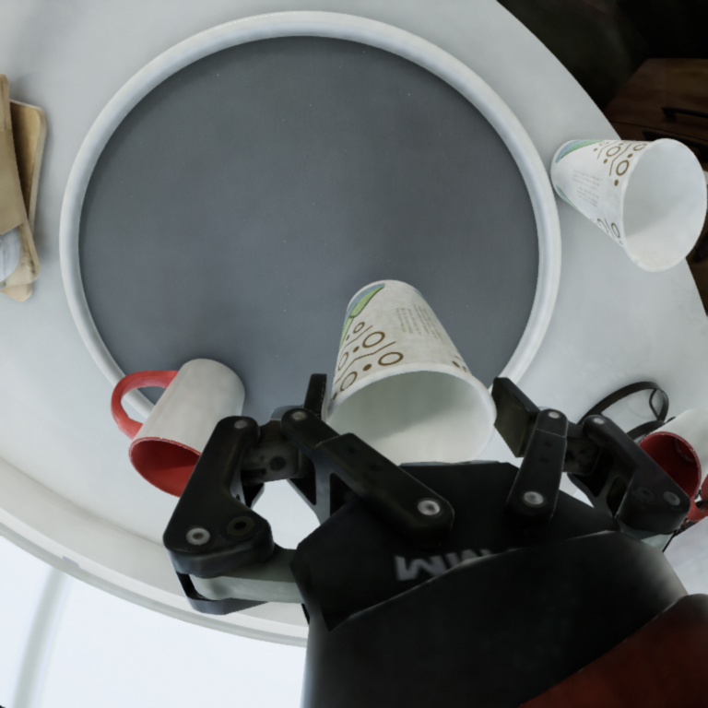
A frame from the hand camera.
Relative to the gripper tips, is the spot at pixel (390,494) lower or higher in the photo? Lower
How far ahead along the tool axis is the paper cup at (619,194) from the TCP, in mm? Approx. 16 mm
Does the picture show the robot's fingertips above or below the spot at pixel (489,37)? Below
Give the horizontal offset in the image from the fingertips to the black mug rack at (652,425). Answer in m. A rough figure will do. 0.37 m right
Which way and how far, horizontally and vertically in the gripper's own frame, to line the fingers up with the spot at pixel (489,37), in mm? 77 mm right, then 235 mm up
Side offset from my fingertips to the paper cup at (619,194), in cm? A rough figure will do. 13 cm right
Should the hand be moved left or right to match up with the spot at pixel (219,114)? Left
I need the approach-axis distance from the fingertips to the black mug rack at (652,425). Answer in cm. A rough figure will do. Approx. 14 cm
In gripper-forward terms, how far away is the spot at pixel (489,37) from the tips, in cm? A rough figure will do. Approx. 9 cm
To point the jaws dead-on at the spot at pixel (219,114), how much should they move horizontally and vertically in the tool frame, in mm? 117 mm left, then 163 mm up
